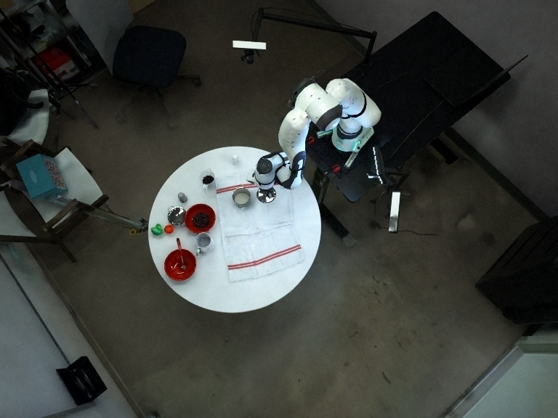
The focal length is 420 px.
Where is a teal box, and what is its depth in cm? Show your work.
Position in the image: (42, 180)
Edge pixels: (32, 156), (50, 195)
Span in pixels = sqrt((50 - 32)^2 + (195 - 156)^2) = 43 px
Actual span ≈ 24.5 cm
Distance from the camera = focal length * actual span / span in pixels = 420 * 24.5 / 43 = 239.3 cm
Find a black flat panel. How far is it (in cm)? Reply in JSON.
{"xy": [474, 75], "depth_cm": 234.6}
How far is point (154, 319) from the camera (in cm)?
280.2
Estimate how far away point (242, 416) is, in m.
2.619
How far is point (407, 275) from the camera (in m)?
2.888
